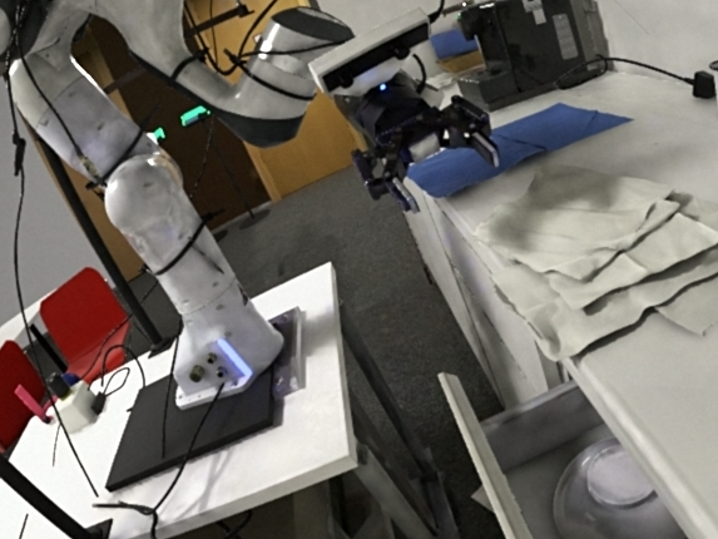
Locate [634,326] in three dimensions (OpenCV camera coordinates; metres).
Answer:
(0.216, 0.042, 0.352)

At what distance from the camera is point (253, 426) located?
68.9 centimetres

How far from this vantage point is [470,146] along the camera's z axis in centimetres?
50.7

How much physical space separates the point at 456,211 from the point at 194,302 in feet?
1.36

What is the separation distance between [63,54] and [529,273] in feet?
2.27

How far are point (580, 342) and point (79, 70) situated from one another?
73.4 centimetres

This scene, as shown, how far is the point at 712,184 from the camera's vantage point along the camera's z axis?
477 millimetres

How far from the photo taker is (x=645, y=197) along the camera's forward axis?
1.528 feet

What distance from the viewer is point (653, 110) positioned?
751mm

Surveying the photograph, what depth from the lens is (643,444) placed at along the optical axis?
266 millimetres

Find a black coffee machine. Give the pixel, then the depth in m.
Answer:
(551, 31), 1.017 m

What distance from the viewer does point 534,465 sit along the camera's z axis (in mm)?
509

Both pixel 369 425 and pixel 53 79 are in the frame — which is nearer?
pixel 53 79

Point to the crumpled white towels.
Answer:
[595,199]

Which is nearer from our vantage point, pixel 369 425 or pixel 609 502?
pixel 609 502

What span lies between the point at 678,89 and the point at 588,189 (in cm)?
51.9

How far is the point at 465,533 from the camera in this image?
1.18 m

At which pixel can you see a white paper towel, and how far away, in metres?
(664, 251), 0.388 metres

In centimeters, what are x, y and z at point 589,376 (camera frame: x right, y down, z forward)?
(16.9, 7.8, 33.8)

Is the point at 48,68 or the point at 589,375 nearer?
the point at 589,375
